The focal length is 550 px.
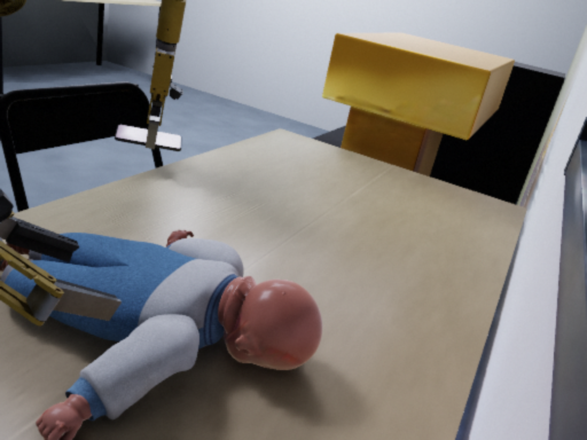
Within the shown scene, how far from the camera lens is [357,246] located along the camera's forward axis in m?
1.145

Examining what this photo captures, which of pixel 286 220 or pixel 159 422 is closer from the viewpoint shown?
pixel 159 422

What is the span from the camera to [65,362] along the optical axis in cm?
68.2

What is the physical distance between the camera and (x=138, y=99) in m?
1.625

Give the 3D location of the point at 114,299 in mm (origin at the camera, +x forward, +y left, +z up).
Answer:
(499, 163, -72)

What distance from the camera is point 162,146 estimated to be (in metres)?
1.308

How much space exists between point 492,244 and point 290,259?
542mm

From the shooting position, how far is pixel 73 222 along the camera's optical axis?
3.299ft

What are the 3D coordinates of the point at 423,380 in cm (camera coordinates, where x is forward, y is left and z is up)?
(78.5, -18.6, -23.0)

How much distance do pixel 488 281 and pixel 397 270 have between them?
198 mm

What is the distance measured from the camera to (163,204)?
1.150 m

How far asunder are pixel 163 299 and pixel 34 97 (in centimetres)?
88.8

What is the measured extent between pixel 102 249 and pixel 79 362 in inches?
6.93

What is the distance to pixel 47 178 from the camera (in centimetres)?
291.3

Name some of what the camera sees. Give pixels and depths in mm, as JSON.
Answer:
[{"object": "phone", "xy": [124, 134], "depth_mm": 1301}]

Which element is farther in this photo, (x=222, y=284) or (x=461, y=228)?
(x=461, y=228)

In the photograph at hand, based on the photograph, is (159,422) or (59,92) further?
(59,92)

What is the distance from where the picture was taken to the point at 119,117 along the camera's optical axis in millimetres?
1560
